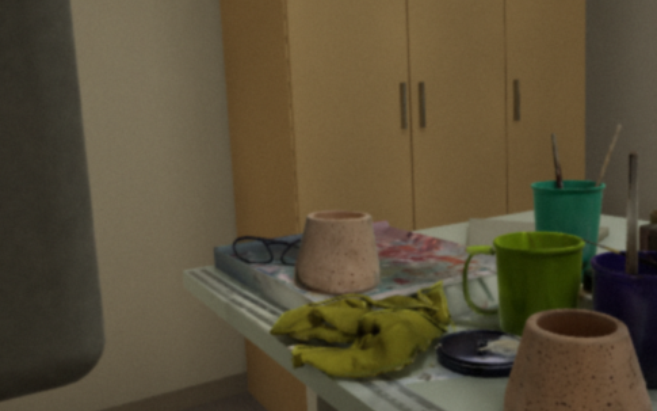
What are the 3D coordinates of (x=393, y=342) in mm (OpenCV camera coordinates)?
(57, 119, 544)

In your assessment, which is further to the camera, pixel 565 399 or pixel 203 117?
pixel 203 117

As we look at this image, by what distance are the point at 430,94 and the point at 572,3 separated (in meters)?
0.72

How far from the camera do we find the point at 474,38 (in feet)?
6.58

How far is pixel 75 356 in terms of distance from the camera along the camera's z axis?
297mm

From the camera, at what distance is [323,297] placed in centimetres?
72.7

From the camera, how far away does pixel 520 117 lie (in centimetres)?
214.1

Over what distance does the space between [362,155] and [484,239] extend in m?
0.90

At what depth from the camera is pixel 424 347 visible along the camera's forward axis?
55.5cm

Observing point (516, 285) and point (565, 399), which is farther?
point (516, 285)

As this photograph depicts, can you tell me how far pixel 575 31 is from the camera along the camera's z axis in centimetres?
222.3

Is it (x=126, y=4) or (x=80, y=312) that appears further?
(x=126, y=4)

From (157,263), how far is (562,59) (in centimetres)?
159.0

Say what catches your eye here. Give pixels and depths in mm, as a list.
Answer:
- yellow green cloth [400,337]: 546 mm
- beige speckled pot [325,266]: 746 mm
- lime green mug [556,282]: 586 mm
- navy blue lid [489,350]: 561 mm

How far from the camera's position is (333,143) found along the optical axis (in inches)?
70.94

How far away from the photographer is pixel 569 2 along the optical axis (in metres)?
2.19

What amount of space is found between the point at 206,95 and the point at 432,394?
180.5 centimetres

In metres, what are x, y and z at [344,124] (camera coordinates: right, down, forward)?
(0.048, -0.236, 1.812)
